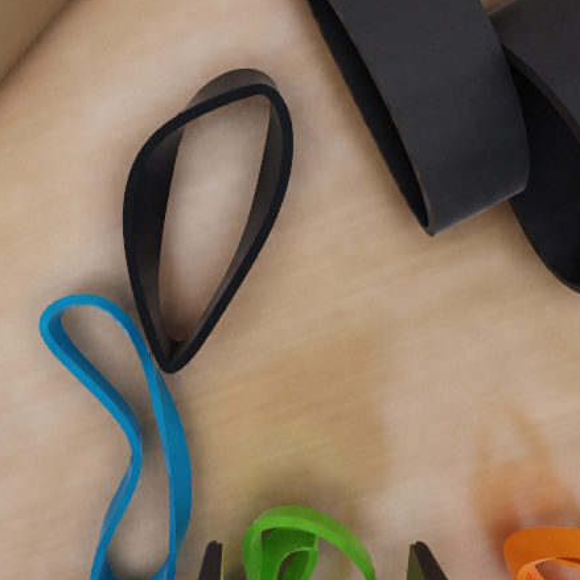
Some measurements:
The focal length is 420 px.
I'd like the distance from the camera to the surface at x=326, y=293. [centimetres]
Maybe 8.5 cm.
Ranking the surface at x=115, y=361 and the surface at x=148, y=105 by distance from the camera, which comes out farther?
Probably the surface at x=115, y=361.
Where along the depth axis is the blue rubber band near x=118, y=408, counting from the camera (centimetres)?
About 8.5 cm.
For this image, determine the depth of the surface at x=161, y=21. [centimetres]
6.1 cm or so.
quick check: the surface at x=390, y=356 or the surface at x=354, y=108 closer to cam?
Pretty sure it's the surface at x=354, y=108.
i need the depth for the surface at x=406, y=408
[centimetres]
Around 9.8 cm.
